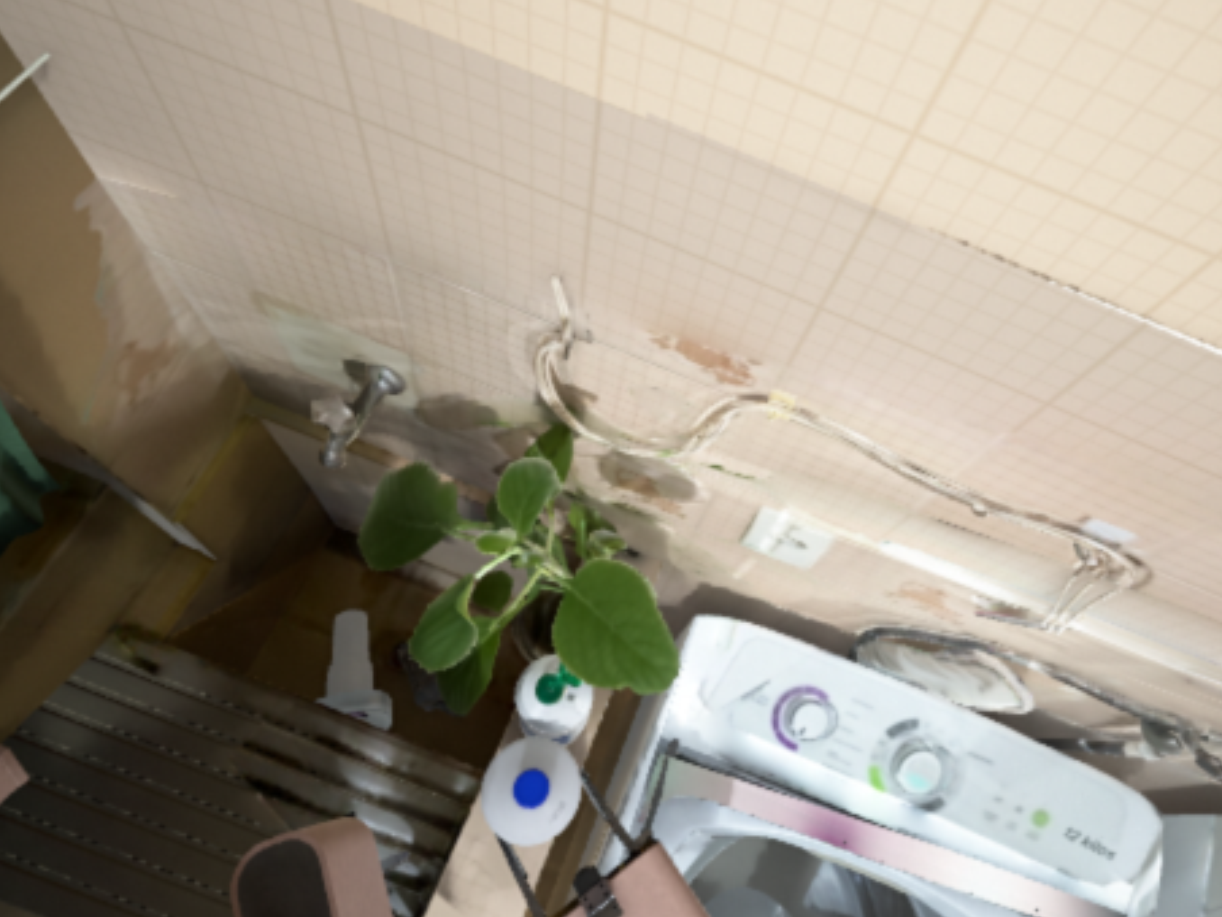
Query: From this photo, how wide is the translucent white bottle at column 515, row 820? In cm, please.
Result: around 8.7 cm
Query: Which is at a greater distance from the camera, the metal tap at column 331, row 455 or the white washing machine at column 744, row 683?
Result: the white washing machine
